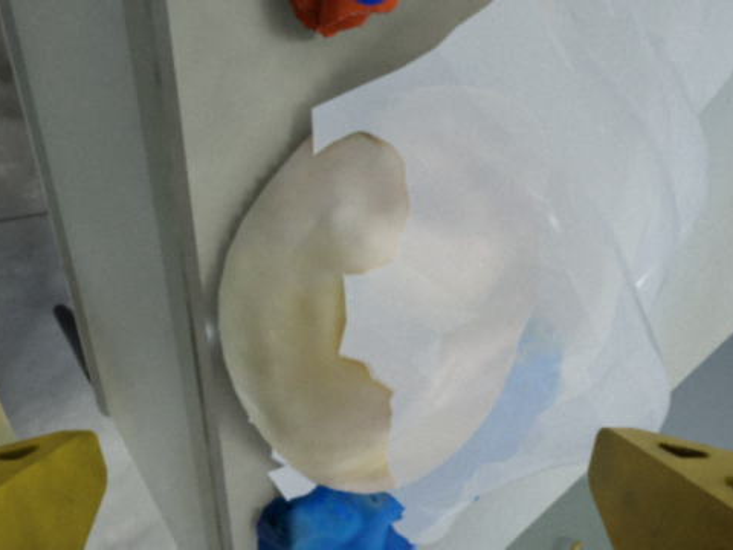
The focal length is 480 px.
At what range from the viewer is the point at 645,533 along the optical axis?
0.264 ft

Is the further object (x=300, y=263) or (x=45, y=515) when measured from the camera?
(x=300, y=263)

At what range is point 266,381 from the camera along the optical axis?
0.117m

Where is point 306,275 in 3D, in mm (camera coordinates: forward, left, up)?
(111, 14, 0)

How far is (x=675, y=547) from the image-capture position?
7.3 centimetres

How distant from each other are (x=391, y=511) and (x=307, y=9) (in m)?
0.158

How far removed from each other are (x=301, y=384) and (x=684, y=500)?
7.4 cm

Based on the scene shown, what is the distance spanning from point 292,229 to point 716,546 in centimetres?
9.0

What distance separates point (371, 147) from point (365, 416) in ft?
0.215

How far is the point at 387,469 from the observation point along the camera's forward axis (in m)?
0.157

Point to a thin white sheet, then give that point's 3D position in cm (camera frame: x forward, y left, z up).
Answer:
[489,174], at (11.3, -2.8, 2.3)

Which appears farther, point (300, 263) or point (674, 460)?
point (300, 263)

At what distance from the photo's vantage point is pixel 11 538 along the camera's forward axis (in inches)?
2.65

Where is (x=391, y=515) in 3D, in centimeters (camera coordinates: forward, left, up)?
(17.4, -0.8, -8.6)

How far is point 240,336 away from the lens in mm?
118

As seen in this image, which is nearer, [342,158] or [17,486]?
[17,486]

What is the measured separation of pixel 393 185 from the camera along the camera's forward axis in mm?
115

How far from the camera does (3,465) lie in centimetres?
7.1
